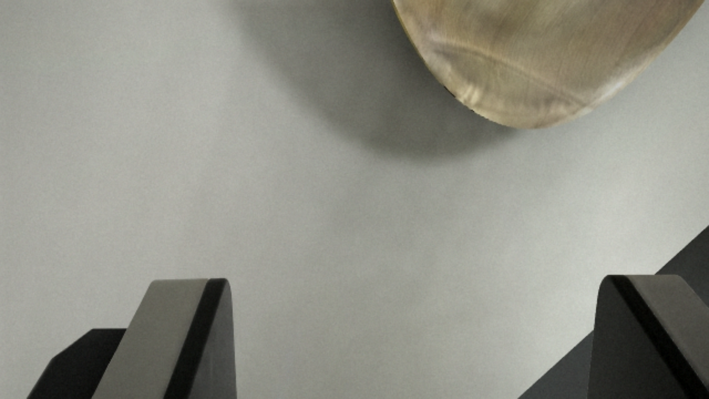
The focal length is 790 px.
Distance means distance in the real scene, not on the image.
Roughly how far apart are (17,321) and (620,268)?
340 millimetres

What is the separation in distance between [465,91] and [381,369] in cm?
13.7

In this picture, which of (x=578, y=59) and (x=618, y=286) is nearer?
(x=618, y=286)

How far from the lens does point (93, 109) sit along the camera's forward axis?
8.78 inches

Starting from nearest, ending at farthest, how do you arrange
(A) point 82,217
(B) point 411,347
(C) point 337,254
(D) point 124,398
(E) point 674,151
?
(D) point 124,398
(A) point 82,217
(C) point 337,254
(B) point 411,347
(E) point 674,151

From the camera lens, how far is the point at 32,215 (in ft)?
0.73

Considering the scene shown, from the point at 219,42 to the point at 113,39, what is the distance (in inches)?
1.32

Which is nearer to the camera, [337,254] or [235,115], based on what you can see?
[235,115]

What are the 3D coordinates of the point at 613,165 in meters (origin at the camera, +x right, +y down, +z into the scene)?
(0.135, -0.018, 0.411)

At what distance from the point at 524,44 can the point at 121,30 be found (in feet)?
0.54

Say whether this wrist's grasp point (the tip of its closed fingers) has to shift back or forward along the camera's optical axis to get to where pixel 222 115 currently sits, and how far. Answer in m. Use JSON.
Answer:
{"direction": "forward", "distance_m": 0.175}

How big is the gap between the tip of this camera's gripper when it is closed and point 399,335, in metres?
0.28

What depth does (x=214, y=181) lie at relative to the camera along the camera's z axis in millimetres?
258

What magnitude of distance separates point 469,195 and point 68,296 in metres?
0.17

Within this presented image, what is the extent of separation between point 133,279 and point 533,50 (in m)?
0.18

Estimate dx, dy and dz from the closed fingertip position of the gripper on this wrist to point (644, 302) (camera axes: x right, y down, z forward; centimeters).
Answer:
(1.8, -0.7, -1.2)

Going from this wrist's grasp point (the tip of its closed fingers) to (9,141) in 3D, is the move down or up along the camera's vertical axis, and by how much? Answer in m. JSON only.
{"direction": "up", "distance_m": 0.031}

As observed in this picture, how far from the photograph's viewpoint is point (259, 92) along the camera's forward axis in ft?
0.84

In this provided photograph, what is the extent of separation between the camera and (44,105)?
21.4 cm

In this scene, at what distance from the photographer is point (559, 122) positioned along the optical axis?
0.32 meters

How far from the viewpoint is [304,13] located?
25.6 centimetres

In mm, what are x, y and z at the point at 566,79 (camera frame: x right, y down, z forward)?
(88, -50, 327)

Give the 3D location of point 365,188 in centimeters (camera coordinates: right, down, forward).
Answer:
(0.4, -0.4, 30.3)

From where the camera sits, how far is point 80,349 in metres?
0.06

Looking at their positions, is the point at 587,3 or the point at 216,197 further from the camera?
the point at 587,3

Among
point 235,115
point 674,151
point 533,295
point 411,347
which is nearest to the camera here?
point 235,115

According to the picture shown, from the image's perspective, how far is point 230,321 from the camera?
0.233 feet
